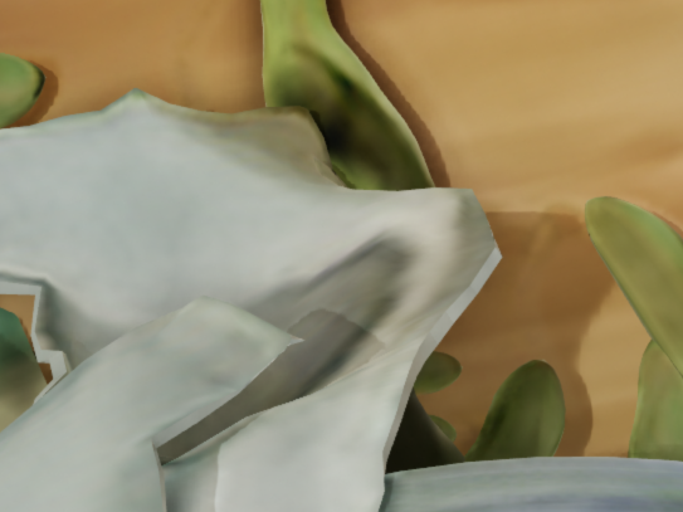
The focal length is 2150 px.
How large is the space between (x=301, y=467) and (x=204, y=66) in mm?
107

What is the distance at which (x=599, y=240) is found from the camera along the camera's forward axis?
333mm

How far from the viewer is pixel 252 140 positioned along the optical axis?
1.044ft

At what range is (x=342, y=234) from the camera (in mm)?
299

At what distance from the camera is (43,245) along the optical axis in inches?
11.85

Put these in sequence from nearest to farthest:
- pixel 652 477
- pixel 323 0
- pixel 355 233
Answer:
pixel 652 477, pixel 355 233, pixel 323 0

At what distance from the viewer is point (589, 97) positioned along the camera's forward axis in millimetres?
346

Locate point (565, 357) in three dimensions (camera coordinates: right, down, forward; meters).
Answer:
(0.035, 0.016, 0.340)

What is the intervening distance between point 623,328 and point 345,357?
0.233 ft

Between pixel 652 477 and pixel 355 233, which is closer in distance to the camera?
pixel 652 477

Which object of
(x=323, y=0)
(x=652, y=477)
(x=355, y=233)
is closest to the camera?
(x=652, y=477)

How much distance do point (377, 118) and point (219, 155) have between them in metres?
0.027

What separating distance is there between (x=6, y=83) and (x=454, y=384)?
0.084 metres

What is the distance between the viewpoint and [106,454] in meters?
0.244

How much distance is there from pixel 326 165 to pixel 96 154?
0.114ft

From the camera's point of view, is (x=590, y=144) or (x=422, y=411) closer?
(x=422, y=411)

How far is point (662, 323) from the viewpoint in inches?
12.91

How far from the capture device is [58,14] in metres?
0.345

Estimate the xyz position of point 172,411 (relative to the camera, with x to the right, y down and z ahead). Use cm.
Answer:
(-1.9, 1.8, 24.6)

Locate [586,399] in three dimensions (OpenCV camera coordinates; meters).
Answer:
(0.039, 0.023, 0.339)

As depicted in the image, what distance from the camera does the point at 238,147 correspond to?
0.317 m

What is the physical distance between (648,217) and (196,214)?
7.2 cm

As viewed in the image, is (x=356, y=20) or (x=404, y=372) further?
(x=356, y=20)
